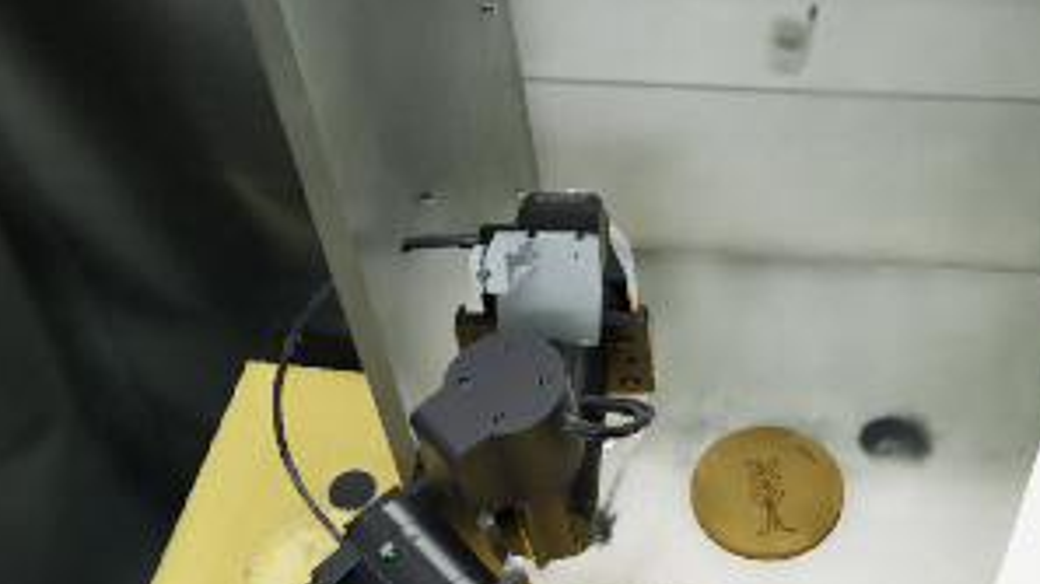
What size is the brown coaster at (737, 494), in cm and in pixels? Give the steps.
Actual size ~ 9.7 cm
Opposite edges: (690, 494), (843, 494)
Size in pixels = 843 - 690 = 153 px
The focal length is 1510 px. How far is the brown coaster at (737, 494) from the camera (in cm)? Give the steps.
Depth = focal length * actual size / size in pixels = 1510 * 9.7 / 153 = 95.7 cm
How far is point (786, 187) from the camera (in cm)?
104.9
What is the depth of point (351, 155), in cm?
67.9
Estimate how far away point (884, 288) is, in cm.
107.6
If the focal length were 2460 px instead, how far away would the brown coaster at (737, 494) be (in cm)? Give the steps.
Depth = focal length * actual size / size in pixels = 2460 * 9.7 / 153 = 156.0 cm
